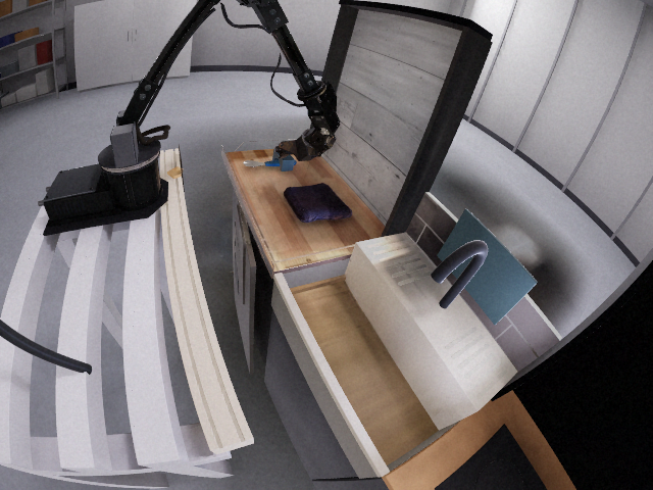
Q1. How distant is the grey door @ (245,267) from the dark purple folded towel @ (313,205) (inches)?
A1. roughly 6.7 inches

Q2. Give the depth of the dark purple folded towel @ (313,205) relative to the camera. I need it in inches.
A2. roughly 21.0 inches

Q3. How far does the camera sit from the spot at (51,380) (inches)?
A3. roughly 22.0 inches

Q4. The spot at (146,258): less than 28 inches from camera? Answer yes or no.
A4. yes

